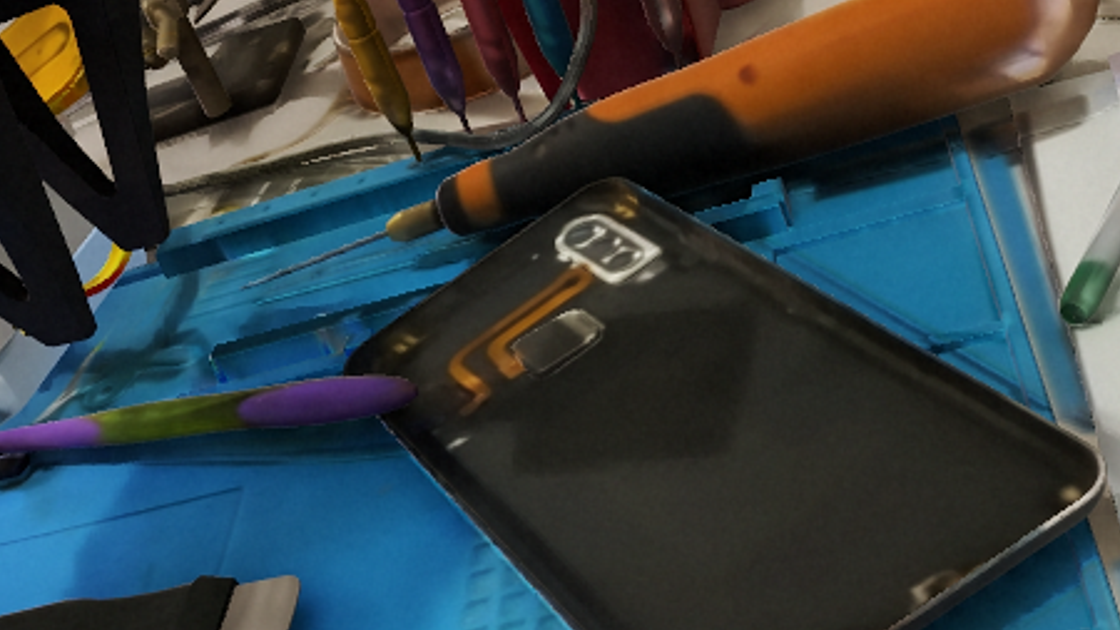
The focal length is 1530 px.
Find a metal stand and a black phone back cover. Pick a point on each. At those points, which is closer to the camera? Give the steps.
Metal stand: at (252, 53), depth: about 55.4 cm
Black phone back cover: at (844, 479), depth: about 27.8 cm
Depths: 27.8 < 55.4
Answer: black phone back cover
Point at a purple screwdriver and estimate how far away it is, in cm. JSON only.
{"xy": [446, 61], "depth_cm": 41.4}
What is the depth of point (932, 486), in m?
0.268
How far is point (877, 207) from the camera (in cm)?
34.8
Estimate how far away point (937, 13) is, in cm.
34.1
